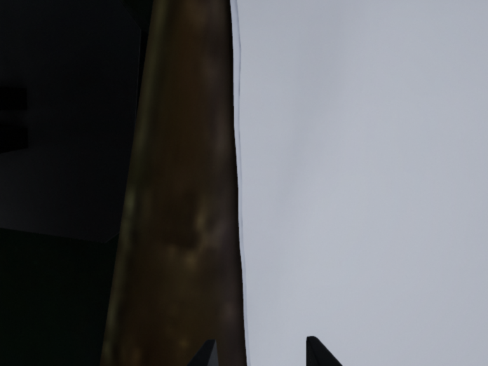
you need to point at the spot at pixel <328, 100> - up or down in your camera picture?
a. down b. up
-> b
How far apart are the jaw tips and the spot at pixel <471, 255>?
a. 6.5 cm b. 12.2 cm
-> b
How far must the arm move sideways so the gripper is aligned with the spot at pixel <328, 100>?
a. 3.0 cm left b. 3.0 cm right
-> b
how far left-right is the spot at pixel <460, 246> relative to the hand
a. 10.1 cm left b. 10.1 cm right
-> b
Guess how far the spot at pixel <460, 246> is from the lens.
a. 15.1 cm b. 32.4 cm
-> a
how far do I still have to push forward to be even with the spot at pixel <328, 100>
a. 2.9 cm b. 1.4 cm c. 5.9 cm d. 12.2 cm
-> c
